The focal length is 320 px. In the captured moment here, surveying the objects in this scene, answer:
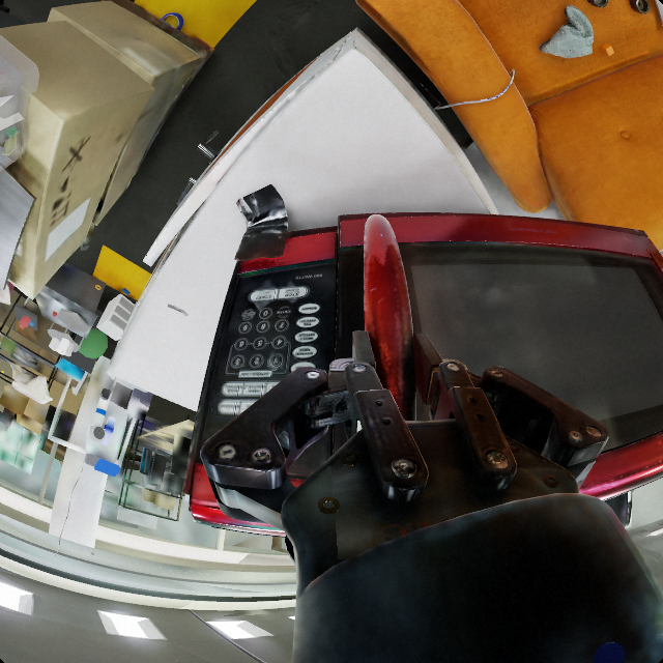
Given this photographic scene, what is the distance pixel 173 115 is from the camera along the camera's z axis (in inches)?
42.34

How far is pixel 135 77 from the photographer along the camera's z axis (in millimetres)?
554

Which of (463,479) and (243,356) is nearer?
(463,479)

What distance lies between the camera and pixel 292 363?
225mm

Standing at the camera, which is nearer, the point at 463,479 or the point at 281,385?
the point at 463,479

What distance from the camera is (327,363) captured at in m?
0.220

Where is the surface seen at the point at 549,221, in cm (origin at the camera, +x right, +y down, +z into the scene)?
(22.0, -11.1, 25.9)

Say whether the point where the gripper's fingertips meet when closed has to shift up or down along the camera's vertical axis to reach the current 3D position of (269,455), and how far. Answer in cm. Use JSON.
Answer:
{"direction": "down", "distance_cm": 2.2}

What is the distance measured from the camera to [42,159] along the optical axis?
1.356 feet

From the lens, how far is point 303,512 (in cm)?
6.5

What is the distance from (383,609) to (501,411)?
0.386 feet

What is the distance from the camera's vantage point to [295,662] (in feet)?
0.108

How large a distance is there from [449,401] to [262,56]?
4.462 feet

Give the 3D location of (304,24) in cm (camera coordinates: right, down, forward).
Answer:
(-9.9, -110.7, 77.8)

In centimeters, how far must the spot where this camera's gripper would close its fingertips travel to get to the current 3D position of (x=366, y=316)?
2.2

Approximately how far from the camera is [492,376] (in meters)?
0.118

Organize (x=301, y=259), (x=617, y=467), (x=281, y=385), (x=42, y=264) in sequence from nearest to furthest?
(x=281, y=385), (x=617, y=467), (x=301, y=259), (x=42, y=264)

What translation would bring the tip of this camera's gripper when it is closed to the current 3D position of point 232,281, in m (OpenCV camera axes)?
(-0.119, -0.055, 0.109)

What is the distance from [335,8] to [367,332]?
4.157ft

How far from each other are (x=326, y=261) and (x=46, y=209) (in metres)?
0.801

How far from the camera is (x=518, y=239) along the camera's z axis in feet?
0.805

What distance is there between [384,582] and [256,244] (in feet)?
0.985

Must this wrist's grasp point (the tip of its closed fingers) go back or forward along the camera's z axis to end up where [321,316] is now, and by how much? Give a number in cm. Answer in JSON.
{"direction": "forward", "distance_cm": 7.5}

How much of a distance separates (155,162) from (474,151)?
57.60 inches

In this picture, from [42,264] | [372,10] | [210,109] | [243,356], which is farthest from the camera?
[210,109]

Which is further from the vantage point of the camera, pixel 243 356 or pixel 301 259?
pixel 301 259

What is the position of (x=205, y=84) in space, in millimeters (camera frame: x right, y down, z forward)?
(-515, -1011, 971)
